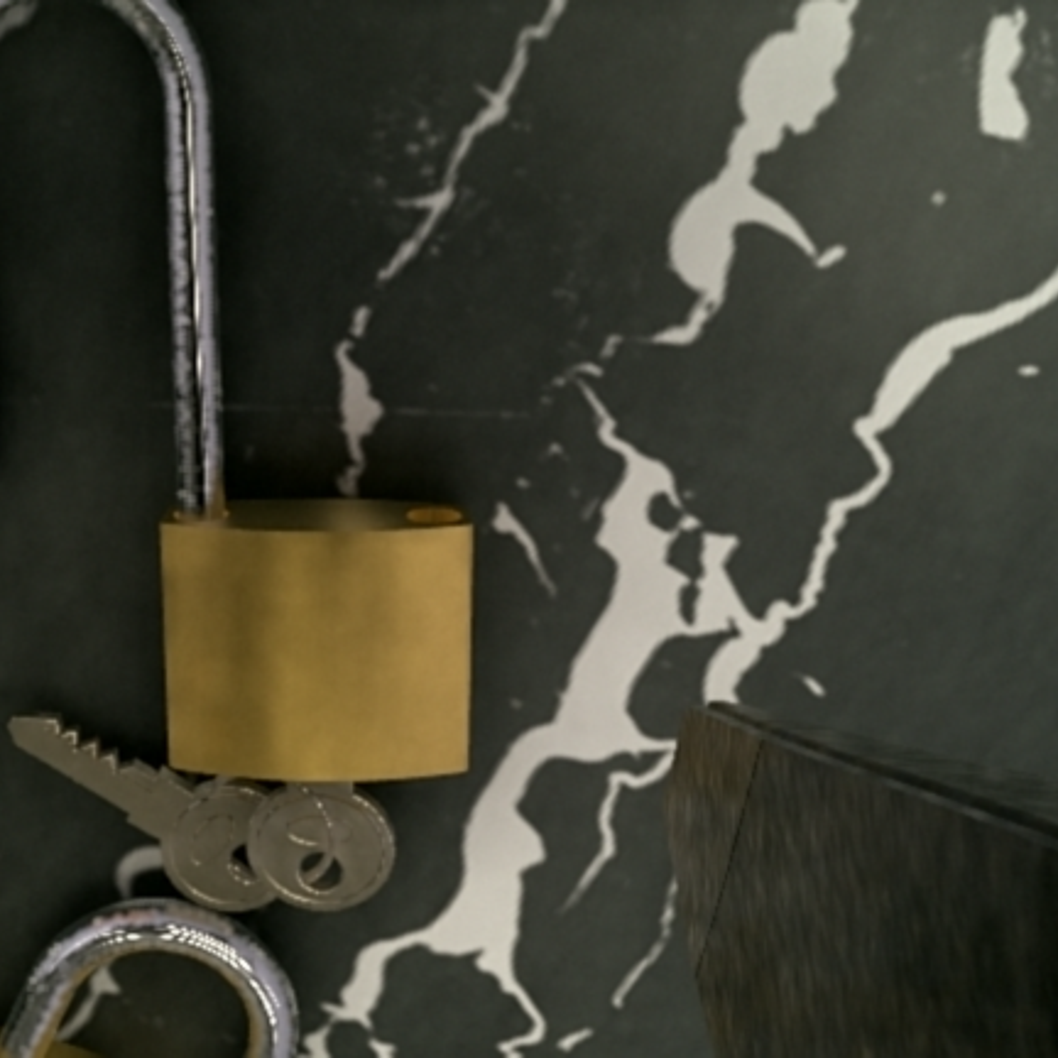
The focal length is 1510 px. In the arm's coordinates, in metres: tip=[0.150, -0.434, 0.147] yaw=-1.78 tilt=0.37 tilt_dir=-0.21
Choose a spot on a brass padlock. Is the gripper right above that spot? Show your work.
Brass padlock: at (348, 694)
Where the gripper would land: (314, 445)
Error right in the picture ≈ 0.003 m
Error up in the picture ≈ -0.021 m
Picture right, in the arm's axes = (cos(yaw), sin(yaw)) = (cos(-1.78), sin(-1.78)) = (-0.208, -0.978)
Picture up, in the arm's axes = (-sin(yaw), cos(yaw)) = (0.978, -0.208)
Move = error right × picture right + error up × picture up = 0.003 × (-0.208, -0.978) + (-0.021) × (0.978, -0.208) = (-0.021, 0.001) m
New position = tip + move = (0.150, -0.434) + (-0.021, 0.001) = (0.129, -0.433) m
Distance to move = √((-0.021)² + 0.001²) = 0.021 m
Lined up (within 0.02 m)? 0.021 ≥ 0.02, so no
